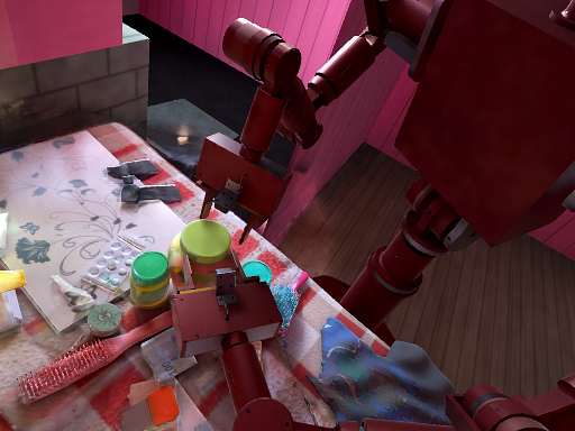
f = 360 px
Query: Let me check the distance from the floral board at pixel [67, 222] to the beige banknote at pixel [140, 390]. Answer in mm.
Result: 357
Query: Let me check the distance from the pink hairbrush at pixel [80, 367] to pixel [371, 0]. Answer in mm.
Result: 842
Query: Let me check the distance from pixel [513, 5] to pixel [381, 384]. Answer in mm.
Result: 627
